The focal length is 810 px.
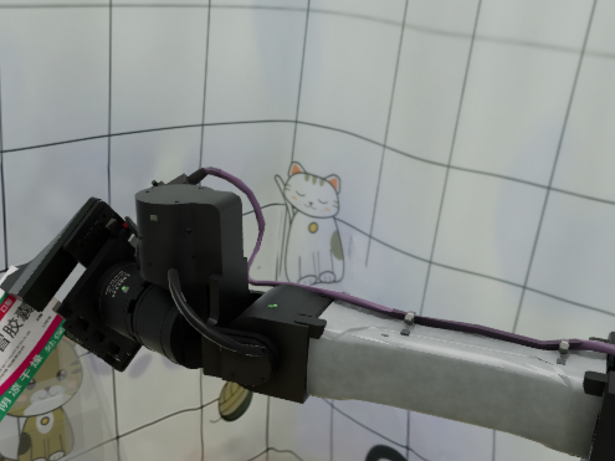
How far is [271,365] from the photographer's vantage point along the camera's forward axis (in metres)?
0.523

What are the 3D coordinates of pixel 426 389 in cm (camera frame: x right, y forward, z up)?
(7.6, 51.6, -10.2)

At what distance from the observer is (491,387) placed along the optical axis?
50.1 cm

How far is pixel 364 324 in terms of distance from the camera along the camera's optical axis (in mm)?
531

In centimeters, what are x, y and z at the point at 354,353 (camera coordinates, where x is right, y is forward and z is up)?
(3.0, 52.2, -8.0)

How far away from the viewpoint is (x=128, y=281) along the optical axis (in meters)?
0.609

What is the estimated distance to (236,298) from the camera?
22.68 inches

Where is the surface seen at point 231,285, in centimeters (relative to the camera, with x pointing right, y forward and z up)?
(-5.4, 56.5, -3.9)

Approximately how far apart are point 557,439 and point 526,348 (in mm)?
58

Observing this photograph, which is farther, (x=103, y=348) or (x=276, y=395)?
(x=103, y=348)

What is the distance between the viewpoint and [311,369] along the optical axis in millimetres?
531

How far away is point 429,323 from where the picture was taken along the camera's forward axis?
531 mm

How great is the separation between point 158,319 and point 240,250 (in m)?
0.077

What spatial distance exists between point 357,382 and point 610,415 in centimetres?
15.3

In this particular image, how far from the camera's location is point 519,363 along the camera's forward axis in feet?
1.625

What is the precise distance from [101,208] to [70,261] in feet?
0.162

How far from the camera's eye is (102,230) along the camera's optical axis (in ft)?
2.115

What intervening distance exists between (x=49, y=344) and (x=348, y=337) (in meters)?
0.319

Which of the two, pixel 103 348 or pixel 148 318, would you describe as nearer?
pixel 148 318

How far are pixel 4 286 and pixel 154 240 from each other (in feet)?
0.654
